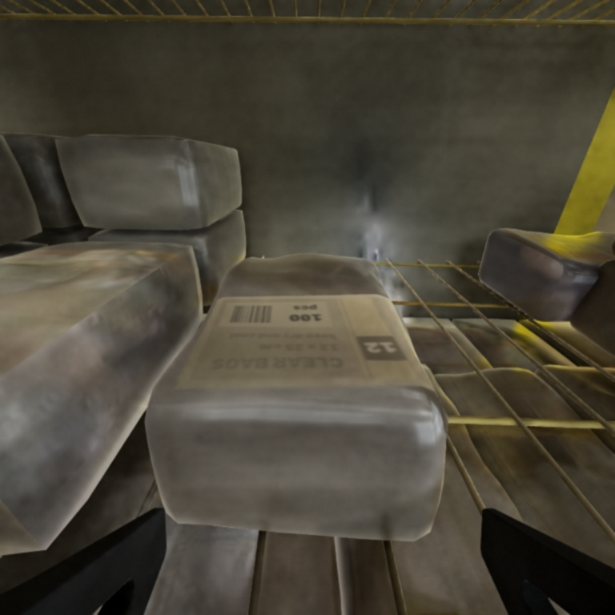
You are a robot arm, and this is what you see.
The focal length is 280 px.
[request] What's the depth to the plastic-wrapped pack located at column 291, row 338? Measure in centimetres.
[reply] 11.8 centimetres
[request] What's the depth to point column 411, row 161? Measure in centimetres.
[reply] 39.6 centimetres
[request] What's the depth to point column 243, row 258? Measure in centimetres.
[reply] 40.9 centimetres
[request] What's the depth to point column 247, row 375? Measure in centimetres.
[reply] 9.6 centimetres
